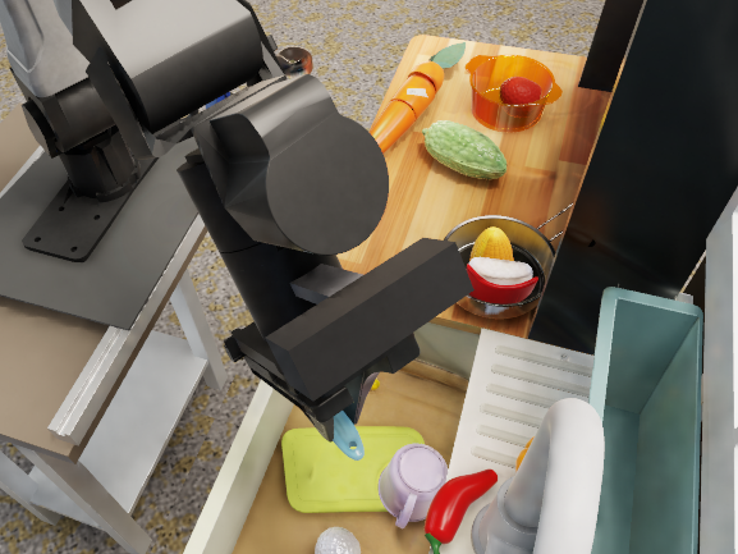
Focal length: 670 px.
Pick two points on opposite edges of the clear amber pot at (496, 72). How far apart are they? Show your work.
Real size ≈ 8.7 cm
Edges: (471, 94), (561, 94)
Apparent size = 561 - 471 = 90 px
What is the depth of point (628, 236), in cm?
42.2
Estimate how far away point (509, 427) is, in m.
0.499
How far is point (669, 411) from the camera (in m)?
0.380
